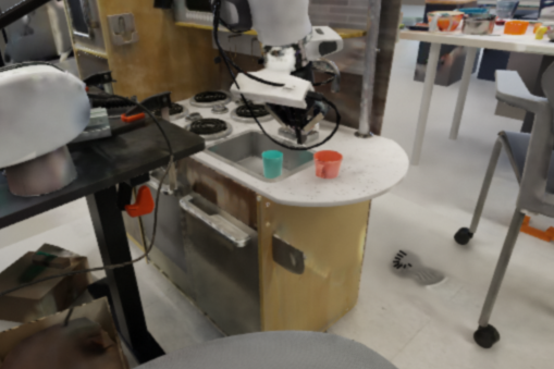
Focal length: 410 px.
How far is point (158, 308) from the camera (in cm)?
128.3
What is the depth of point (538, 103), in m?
0.874
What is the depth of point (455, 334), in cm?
113.4
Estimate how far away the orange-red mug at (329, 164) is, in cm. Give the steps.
Actual size: about 5.2 cm
Edge pixels: (314, 164), (341, 164)
Size in pixels = 341 - 314 = 27 px
Distance = focal length * actual size / size in pixels = 410 * 5.2 / 27 = 79.0 cm
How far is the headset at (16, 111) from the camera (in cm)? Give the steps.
Actual size: about 11.8 cm
Edge pixels: (1, 67), (32, 158)
Size in pixels = sqrt((32 - 1)^2 + (158 - 67)^2) = 96 px
Distance = focal length * actual size / size in pixels = 410 * 11.8 / 96 = 50.4 cm
